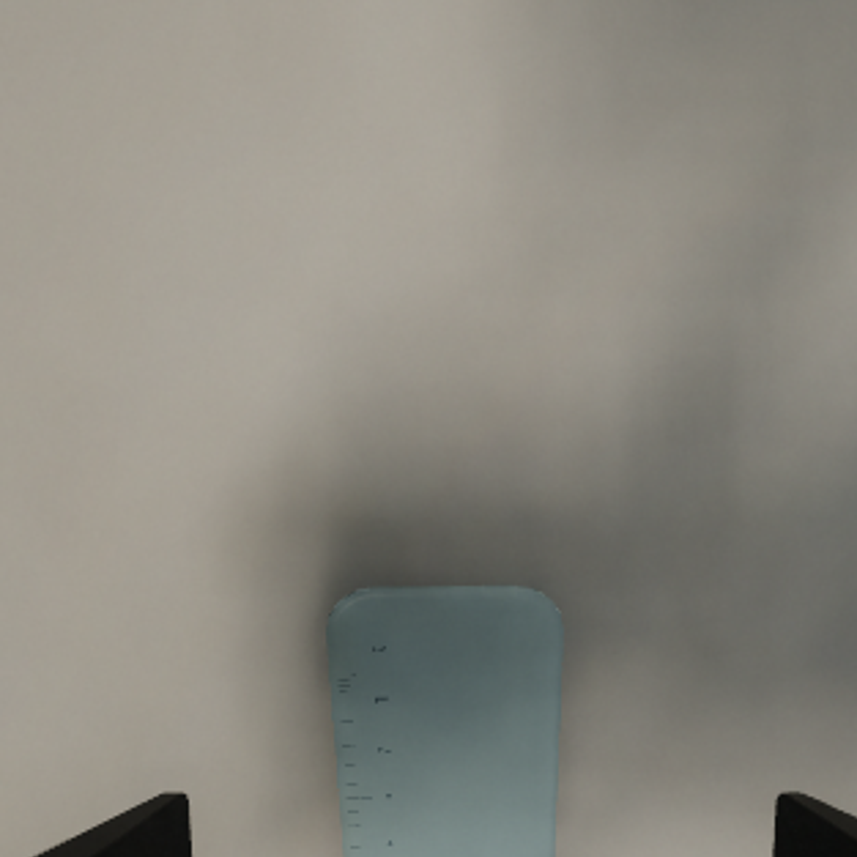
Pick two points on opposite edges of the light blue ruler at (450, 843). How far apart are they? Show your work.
Actual size ≈ 3.8 cm
Opposite edges: (342, 843), (555, 843)
Apparent size = 555 − 342 = 213 px
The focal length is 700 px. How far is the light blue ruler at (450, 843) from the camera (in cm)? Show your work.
Depth = focal length × actual size / apparent size = 700 × 3.8 / 213 = 12.5 cm
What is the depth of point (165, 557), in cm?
10.8
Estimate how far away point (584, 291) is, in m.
0.097
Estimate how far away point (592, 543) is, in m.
0.108
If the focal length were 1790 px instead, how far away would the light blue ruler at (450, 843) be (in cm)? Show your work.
Depth = focal length × actual size / apparent size = 1790 × 3.8 / 213 = 31.9 cm
